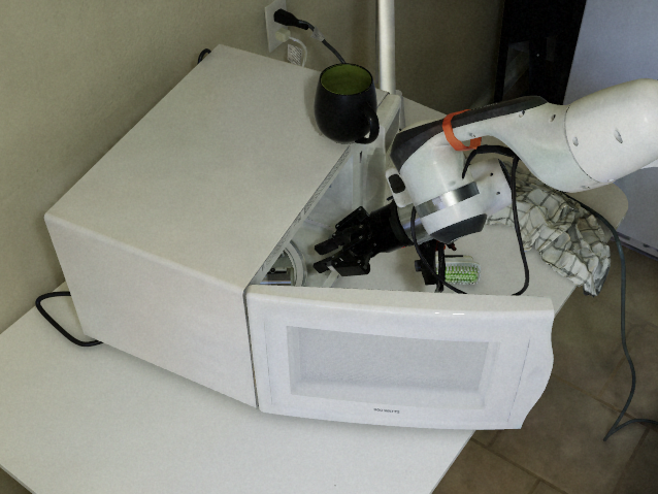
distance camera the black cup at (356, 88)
1.42 meters

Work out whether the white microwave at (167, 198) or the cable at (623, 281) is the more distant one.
The cable

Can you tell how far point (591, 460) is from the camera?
2.18 meters

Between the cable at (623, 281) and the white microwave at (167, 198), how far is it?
0.99 meters

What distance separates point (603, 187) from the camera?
1.79 meters

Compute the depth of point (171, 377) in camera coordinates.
1.46 meters

